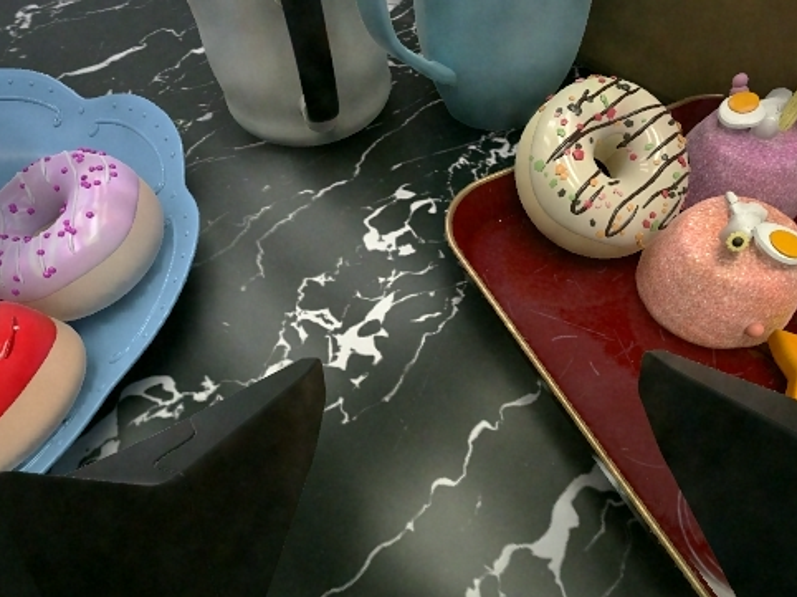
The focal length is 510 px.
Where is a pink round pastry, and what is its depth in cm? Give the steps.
Location: (756, 275)
Opposite edges: (681, 337), (769, 205)
Apparent span = sqrt((769 - 681)^2 + (337 - 205)^2) = 159 px
Physical span: about 5.5 cm
Distance = focal length * physical span / apparent span = 510 * 5.5 / 159 = 17.6 cm
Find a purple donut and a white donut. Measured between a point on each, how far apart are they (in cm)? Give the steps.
Purple donut: at (111, 235), depth: about 17.6 cm
White donut: at (599, 200), depth: about 17.9 cm
Difference across the image: about 17.1 cm
Depth difference = 17.9 - 17.6 = 0.3 cm
Distance = sqrt(difference across the image^2 + depth difference^2) = sqrt(17.1^2 + 0.3^2) = 17.1 cm
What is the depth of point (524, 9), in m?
0.193
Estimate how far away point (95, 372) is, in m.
0.179
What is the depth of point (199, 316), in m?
0.203
